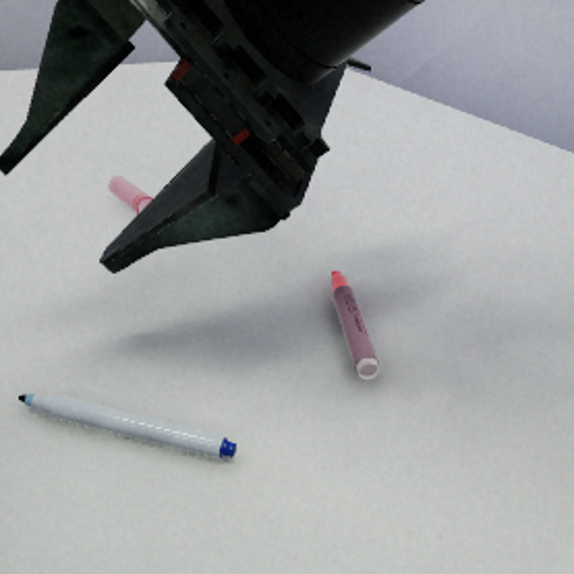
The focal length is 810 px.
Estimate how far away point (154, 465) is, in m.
0.30
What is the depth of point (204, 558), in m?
0.27
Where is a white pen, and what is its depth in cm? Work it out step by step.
Position in the image: (197, 438)
Endpoints: (19, 397), (236, 451)
Size in the image = √((236 − 19)² + (451 − 397)²) = 224 px
True size ≈ 9.0 cm
Depth = focal length × true size ÷ size in the image = 810 × 9.0 ÷ 224 = 32.5 cm
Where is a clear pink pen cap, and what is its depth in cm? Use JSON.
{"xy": [131, 193], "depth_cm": 49.2}
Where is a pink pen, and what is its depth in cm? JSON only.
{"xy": [345, 307], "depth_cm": 40.4}
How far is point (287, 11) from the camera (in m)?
0.26
